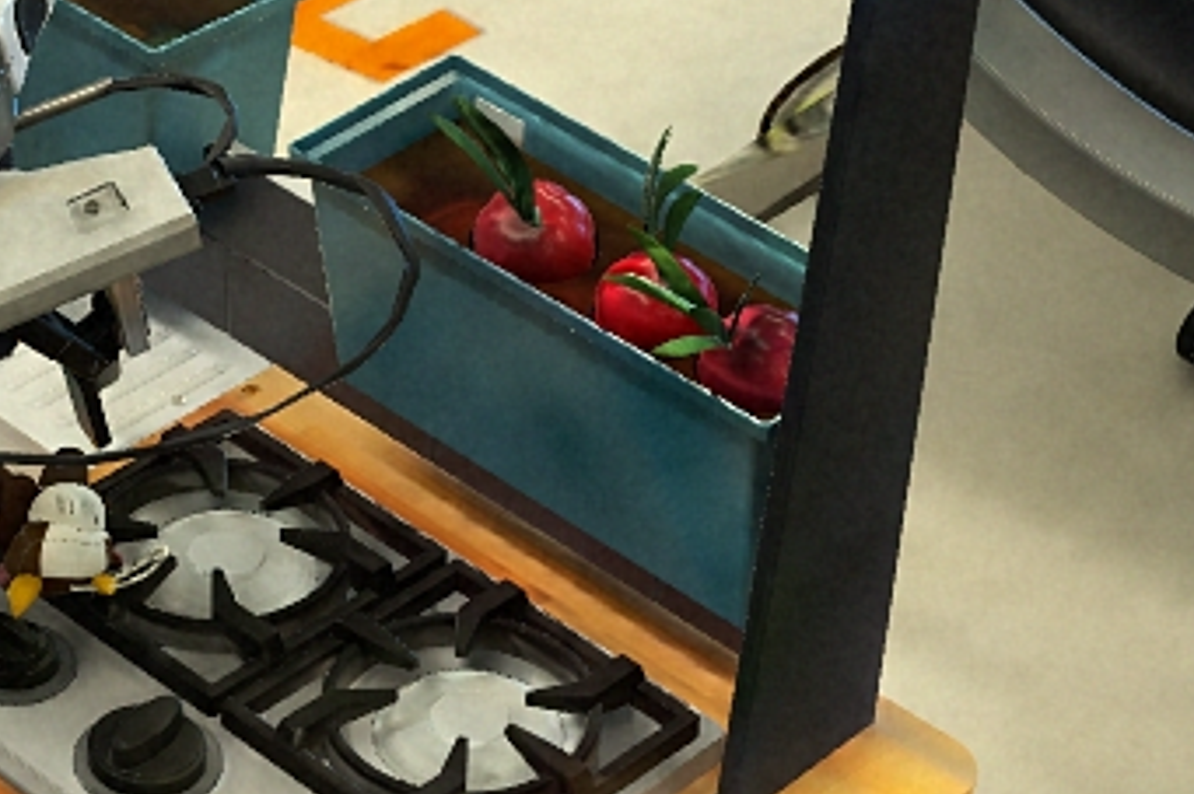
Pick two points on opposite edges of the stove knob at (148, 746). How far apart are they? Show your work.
Actual size ≈ 4.6 cm
Edge pixels: (87, 746), (205, 746)
Apparent size = 205 - 87 = 118 px
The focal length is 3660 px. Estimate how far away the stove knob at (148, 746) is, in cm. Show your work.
Depth = focal length × actual size / apparent size = 3660 × 4.6 / 118 = 142.7 cm
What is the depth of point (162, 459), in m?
1.573
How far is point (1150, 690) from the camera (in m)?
2.374
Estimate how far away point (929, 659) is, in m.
2.393
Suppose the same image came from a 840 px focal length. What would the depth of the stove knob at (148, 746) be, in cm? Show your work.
Depth = focal length × actual size / apparent size = 840 × 4.6 / 118 = 32.7 cm
